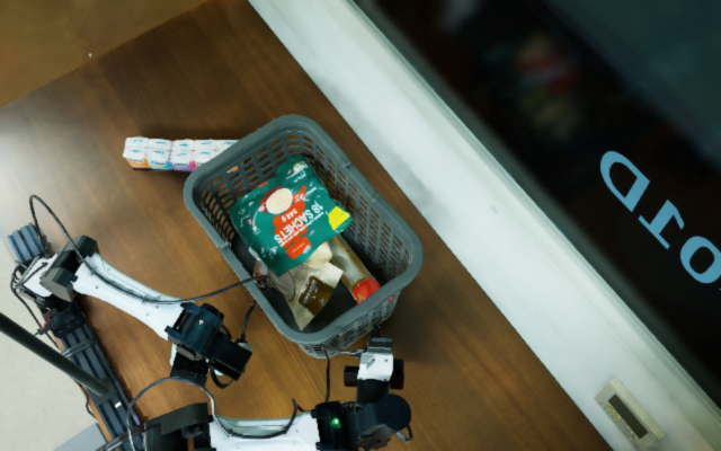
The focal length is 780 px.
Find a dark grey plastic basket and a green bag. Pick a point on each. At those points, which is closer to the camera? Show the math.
Dark grey plastic basket: pixel (336, 325), depth ≈ 136.3 cm
Green bag: pixel (304, 223), depth ≈ 154.7 cm
Comparison: 136.3 < 154.7
Answer: dark grey plastic basket
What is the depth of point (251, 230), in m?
1.555
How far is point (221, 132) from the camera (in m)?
1.886
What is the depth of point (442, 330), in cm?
164.6
